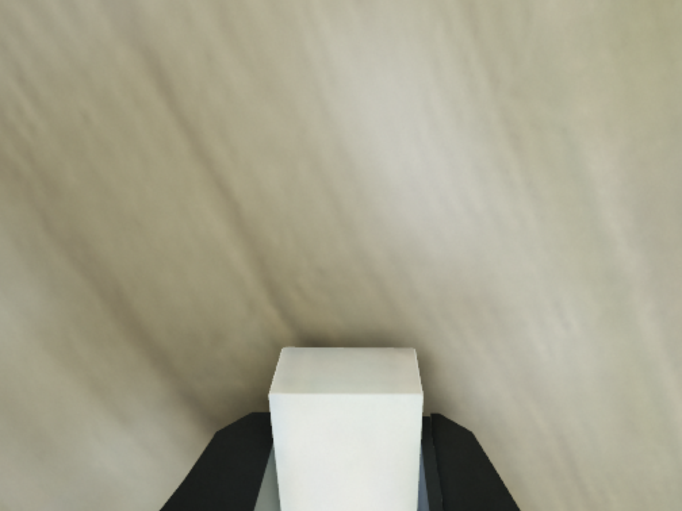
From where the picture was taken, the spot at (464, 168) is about 0.082 meters away.
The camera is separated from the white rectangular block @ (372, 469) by 0.092 meters.
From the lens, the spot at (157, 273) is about 0.095 meters away.
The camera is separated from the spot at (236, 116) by 0.080 meters.
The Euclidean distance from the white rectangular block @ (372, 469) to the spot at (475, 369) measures 0.031 meters.
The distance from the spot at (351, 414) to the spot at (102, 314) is 0.058 meters.
